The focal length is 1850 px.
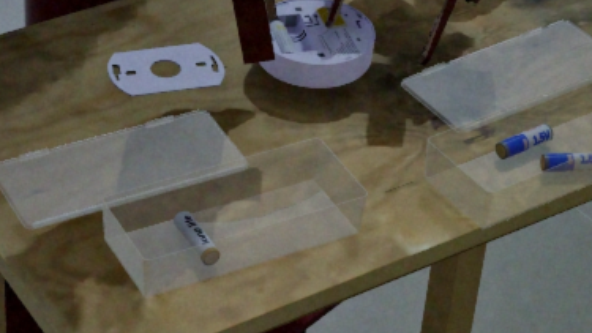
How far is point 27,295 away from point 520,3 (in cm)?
56.1

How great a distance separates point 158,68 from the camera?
1511 mm

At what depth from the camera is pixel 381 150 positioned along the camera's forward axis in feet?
4.745

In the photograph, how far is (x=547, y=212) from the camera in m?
1.421

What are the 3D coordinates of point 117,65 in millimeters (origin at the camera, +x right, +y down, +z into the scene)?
(-146, -83, 1508)

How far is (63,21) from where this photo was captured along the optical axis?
155.6 centimetres

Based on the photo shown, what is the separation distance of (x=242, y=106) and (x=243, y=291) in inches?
8.53

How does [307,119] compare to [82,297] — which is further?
[307,119]

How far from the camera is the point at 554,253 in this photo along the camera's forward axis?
8.042 ft

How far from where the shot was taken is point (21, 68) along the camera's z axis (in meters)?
1.498

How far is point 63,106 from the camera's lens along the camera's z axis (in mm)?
1462

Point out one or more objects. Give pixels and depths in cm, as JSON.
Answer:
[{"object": "white battery", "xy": [188, 229], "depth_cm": 133.2}, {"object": "blue-white battery", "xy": [505, 150], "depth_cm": 143.6}, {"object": "white cover plate", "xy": [141, 84], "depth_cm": 148.9}, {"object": "clear plastic box", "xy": [584, 108], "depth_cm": 149.6}]

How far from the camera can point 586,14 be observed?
162.1 cm

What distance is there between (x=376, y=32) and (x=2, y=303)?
15.75 inches

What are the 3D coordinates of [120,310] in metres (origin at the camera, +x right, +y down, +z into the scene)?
(-0.122, 0.100, 1.283)

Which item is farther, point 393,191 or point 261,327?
point 393,191

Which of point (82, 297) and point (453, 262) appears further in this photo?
point (453, 262)

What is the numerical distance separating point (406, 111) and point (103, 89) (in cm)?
24.4
